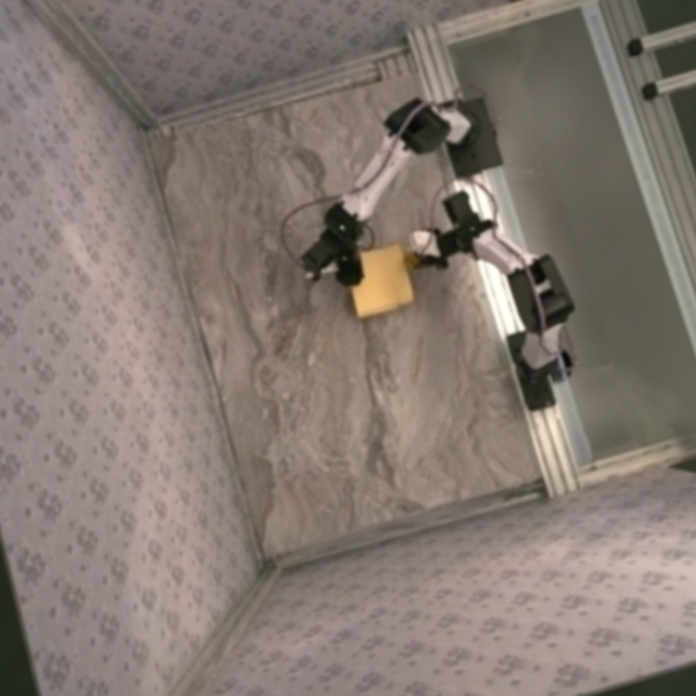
range to point (137, 168) (centimetres): 158
farther one between point (169, 237) and point (206, 530): point (169, 237)
measured depth of point (103, 58) (centimetres): 139
point (187, 134) distance from viewpoint (centimetres): 166
distance camera to point (359, 21) (centimetres): 155
camera range to point (271, 33) (centimetres): 151
direct distance point (137, 168)–point (187, 134) (centimetres): 17
